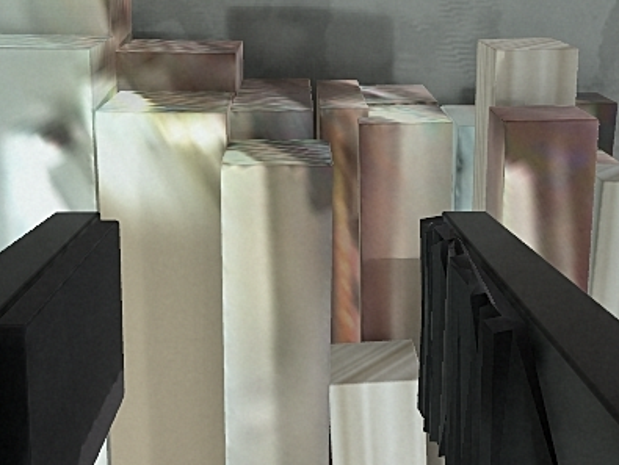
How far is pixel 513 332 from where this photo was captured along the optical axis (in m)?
0.08

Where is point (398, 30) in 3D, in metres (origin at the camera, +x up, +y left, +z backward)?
(0.059, -0.026, -0.245)

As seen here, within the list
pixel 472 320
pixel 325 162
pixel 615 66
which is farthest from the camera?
pixel 615 66

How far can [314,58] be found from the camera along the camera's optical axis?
0.811 ft

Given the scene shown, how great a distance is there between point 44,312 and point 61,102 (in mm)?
117

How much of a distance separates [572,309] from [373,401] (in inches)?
4.86

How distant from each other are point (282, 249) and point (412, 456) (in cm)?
6.0

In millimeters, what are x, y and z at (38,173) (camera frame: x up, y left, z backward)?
(14, 63, -197)

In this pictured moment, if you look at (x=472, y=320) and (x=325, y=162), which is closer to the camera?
(x=472, y=320)

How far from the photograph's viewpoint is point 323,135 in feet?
0.69

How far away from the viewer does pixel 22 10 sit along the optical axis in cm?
21.2

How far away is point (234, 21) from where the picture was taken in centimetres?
24.3

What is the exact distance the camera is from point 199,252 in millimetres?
204

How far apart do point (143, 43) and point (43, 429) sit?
0.549ft

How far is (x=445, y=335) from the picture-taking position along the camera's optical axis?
108 millimetres

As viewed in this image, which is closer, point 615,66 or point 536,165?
point 536,165

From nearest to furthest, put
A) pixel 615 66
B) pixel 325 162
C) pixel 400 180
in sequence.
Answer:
pixel 325 162 < pixel 400 180 < pixel 615 66

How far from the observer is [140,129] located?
0.636 ft

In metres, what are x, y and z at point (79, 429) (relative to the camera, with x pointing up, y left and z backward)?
(-0.023, 0.027, -0.101)

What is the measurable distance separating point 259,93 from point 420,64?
0.05 m

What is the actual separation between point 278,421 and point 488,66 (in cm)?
9.8

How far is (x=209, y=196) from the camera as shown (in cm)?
19.9
